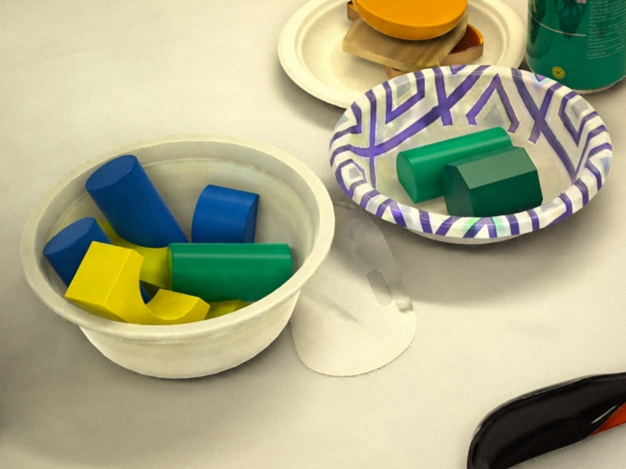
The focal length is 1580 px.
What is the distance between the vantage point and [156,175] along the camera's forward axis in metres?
0.83

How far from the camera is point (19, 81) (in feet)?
3.24

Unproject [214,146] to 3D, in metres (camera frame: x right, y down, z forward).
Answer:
(-0.051, -0.046, 0.825)

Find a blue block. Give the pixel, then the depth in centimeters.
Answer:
(140, 220), 79.9 centimeters

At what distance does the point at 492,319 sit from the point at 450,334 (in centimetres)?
2.4

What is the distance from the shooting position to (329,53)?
98.6cm

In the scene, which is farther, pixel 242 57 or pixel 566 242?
pixel 242 57

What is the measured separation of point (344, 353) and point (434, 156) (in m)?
0.14

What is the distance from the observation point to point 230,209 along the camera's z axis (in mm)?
815

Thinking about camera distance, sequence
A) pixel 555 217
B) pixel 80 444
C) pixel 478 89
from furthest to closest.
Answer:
pixel 478 89, pixel 555 217, pixel 80 444

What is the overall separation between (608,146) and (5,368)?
336mm

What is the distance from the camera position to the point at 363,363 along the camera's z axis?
2.546ft

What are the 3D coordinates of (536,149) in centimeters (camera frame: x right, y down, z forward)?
(12.6, -4.8, 89.0)

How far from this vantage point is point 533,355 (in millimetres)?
774

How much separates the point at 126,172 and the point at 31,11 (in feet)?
0.99

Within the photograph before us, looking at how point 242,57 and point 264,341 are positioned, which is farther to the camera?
point 242,57

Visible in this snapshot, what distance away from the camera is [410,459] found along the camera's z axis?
2.388 ft

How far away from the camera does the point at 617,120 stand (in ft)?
3.01
